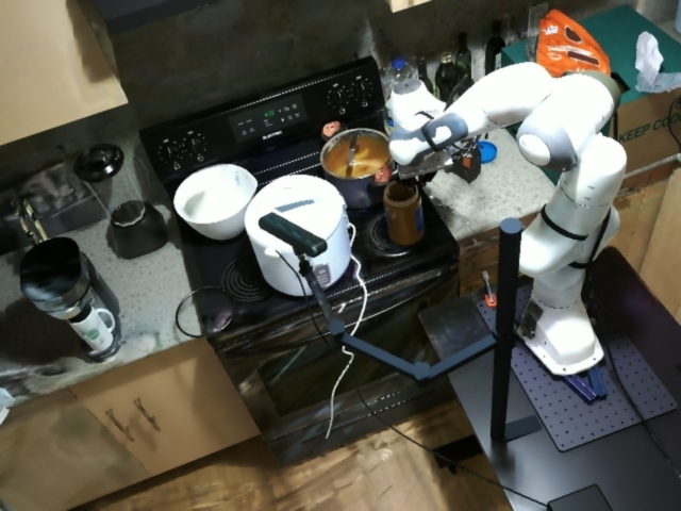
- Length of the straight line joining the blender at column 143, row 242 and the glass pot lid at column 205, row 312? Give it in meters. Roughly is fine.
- 0.4 m
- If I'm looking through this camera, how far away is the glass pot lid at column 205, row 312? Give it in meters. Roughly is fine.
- 1.8 m
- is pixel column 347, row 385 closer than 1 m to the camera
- No
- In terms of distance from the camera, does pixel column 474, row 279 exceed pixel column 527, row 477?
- Yes
